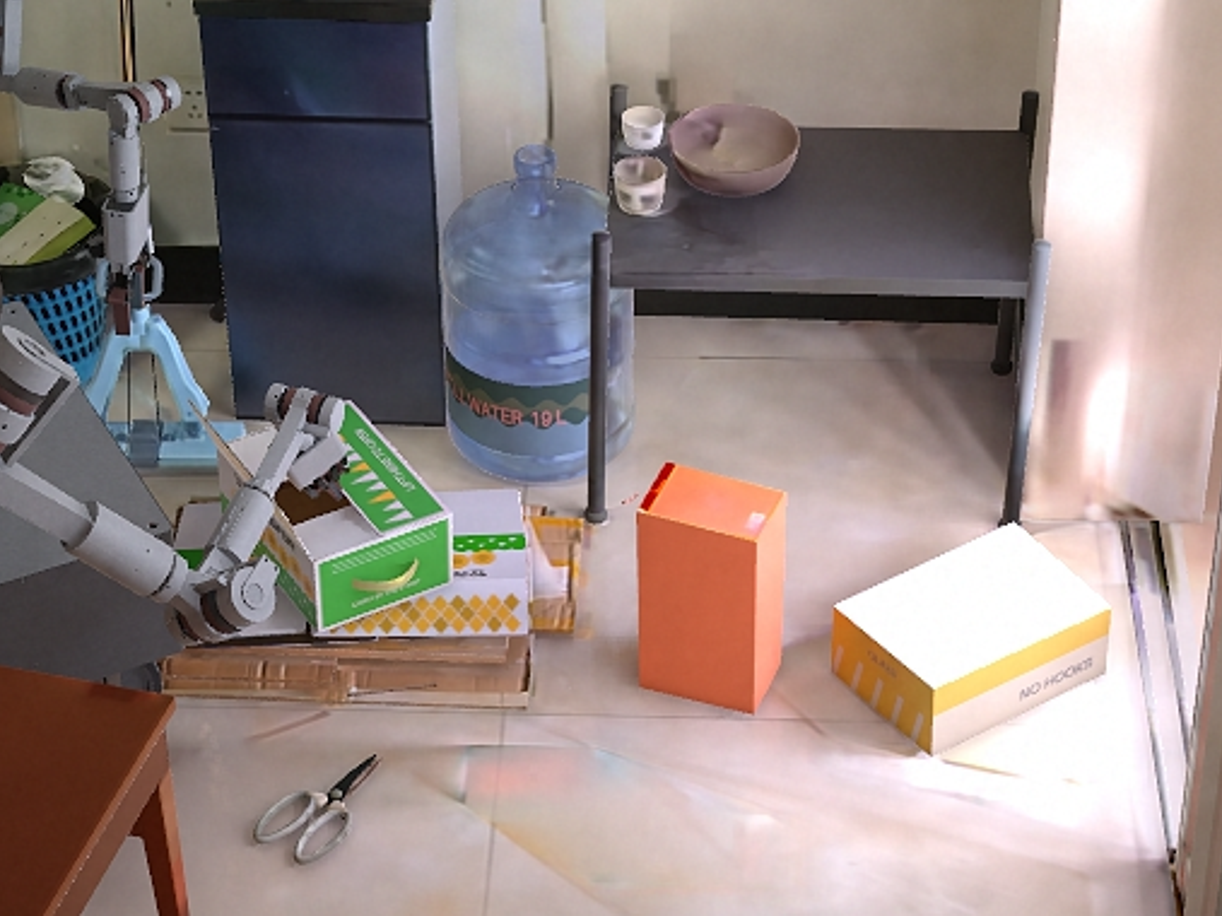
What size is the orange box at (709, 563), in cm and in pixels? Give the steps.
True size ≈ 31.6 cm
Edge pixels: (705, 703), (712, 472)
Size in the image = sqrt((712 - 705)^2 + (703 - 472)^2) = 231 px
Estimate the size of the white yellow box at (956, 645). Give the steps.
True size ≈ 33.0 cm
Edge pixels: (856, 693), (1084, 585)
Size in the image = sqrt((1084 - 856)^2 + (693 - 585)^2) = 252 px
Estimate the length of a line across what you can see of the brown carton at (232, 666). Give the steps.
True size ≈ 22.7 cm
Edge pixels: (164, 664), (334, 670)
Size in the image = sqrt((334 - 164)^2 + (670 - 664)^2) = 170 px
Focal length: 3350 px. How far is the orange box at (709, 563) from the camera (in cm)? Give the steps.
Distance = focal length * true size / size in the image = 3350 * 31.6 / 231 = 458.3 cm
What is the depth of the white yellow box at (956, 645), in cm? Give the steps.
Distance = focal length * true size / size in the image = 3350 * 33.0 / 252 = 438.7 cm
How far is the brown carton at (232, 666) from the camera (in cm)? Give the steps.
Distance = focal length * true size / size in the image = 3350 * 22.7 / 170 = 447.3 cm
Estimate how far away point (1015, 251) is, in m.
4.471
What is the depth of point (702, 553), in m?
4.238
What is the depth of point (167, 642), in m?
4.165
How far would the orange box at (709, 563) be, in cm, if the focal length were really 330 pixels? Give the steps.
Distance = focal length * true size / size in the image = 330 * 31.6 / 231 = 45.1 cm
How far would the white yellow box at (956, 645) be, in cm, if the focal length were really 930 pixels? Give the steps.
Distance = focal length * true size / size in the image = 930 * 33.0 / 252 = 121.8 cm
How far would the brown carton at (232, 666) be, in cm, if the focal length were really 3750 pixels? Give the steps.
Distance = focal length * true size / size in the image = 3750 * 22.7 / 170 = 500.7 cm
